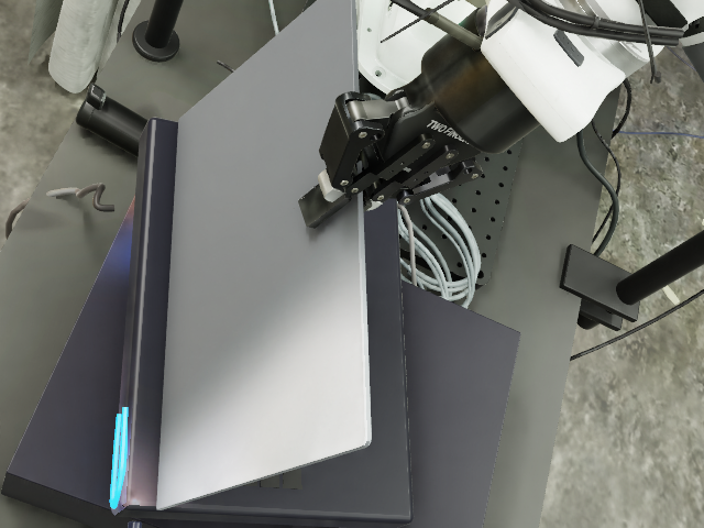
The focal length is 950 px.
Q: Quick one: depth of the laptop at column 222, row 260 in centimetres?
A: roughly 71.5 centimeters
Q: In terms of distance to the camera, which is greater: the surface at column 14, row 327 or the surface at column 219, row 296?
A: the surface at column 14, row 327
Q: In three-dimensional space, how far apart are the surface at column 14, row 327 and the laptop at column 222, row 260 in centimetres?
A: roughly 26.6 centimeters
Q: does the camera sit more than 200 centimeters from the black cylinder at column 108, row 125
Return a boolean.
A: false
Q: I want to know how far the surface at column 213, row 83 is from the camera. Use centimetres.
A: roughly 105.0 centimeters
